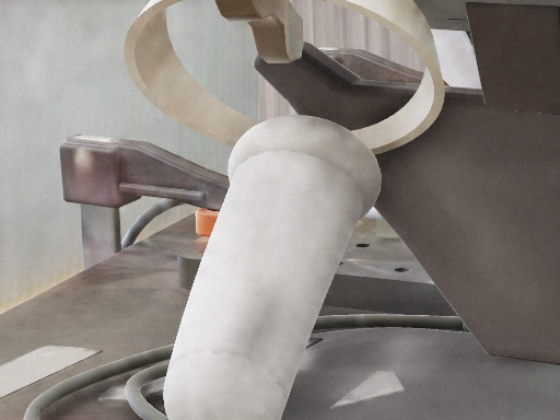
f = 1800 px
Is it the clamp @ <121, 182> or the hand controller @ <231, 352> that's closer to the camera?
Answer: the hand controller
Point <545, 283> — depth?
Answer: 54.8 centimetres
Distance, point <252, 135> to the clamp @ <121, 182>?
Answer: 20.2 centimetres
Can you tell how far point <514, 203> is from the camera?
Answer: 54.5 centimetres
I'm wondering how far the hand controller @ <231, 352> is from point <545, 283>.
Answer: 12.8 centimetres
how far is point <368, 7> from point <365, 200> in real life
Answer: 7.0 centimetres
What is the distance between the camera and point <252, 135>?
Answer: 52.0 centimetres
